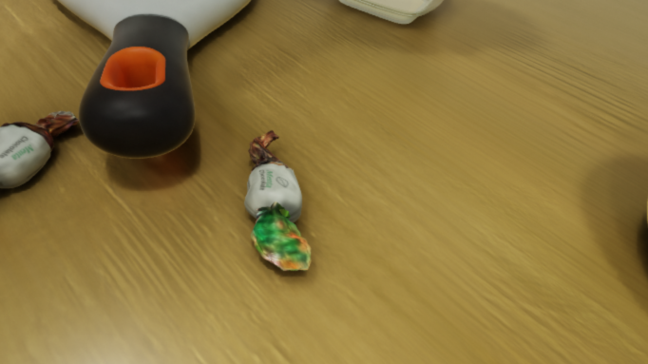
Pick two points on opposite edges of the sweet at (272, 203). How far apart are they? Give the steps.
Physical size ≈ 2.1 cm
Edges: (245, 208), (302, 198)
Apparent size = √((302 - 245)² + (208 - 198)²) = 58 px
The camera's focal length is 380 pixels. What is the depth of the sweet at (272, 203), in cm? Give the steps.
Distance = focal length × physical size / apparent size = 380 × 2.1 / 58 = 13.8 cm
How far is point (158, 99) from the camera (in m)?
0.126
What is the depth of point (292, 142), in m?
0.182
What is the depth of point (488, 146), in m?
0.200
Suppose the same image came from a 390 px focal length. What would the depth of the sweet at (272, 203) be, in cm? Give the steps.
Distance = focal length × physical size / apparent size = 390 × 2.1 / 58 = 14.1 cm
